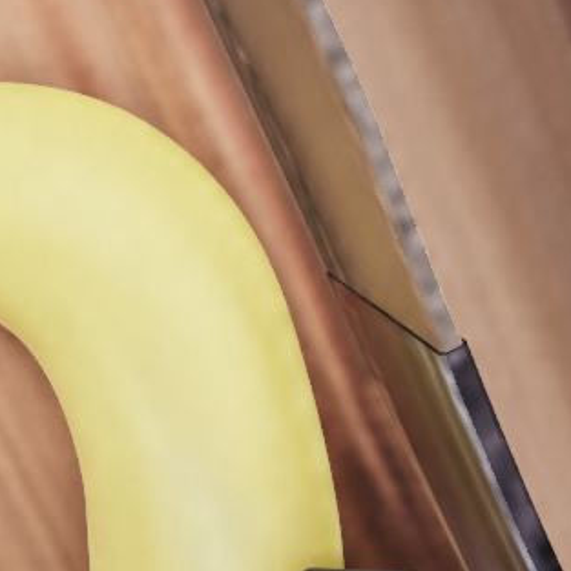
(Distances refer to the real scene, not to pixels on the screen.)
A straight line from the spot at (498, 121) to the spot at (303, 61) would be 1 in long.
A straight line from the spot at (281, 560) to the spot at (26, 307) would be 1 in long.
A straight line from the spot at (236, 365) to the spot at (362, 376) would be 1 in long.
The depth of the spot at (362, 376) is 4 in.
